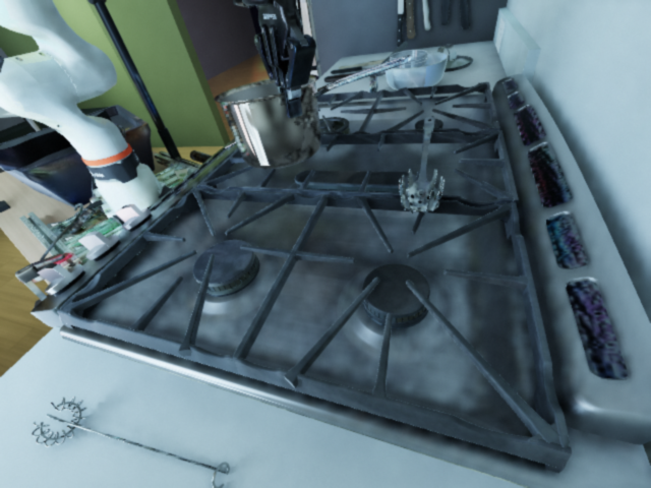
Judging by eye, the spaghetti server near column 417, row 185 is 16 inches from the camera.
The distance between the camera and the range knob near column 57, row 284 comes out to 16 inches.
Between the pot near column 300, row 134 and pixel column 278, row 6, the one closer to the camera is pixel column 278, row 6.
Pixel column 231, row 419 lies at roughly 11 inches from the camera.
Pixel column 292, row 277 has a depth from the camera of 17 inches.
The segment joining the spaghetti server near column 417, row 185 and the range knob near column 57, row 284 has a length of 20 inches.
